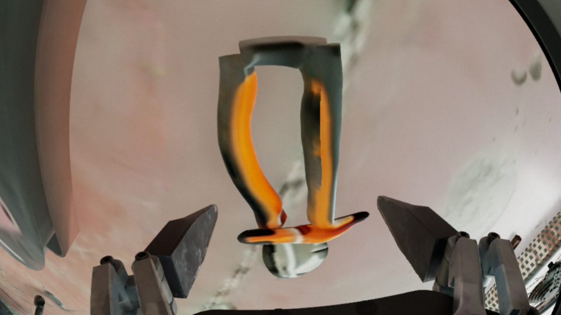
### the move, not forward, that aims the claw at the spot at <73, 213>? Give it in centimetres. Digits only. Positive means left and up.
[21.1, -3.0]

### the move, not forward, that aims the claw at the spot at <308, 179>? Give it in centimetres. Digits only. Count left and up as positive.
[-0.6, 1.0]

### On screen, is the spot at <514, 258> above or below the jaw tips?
below

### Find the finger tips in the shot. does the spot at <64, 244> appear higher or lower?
lower

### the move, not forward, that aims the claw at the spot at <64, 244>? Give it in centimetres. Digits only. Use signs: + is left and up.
[22.1, -5.7]

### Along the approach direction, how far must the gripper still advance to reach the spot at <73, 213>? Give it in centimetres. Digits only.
2.5

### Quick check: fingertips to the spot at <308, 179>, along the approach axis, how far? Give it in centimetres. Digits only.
0.9

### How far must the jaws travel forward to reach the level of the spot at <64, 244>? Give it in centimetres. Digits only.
0.7

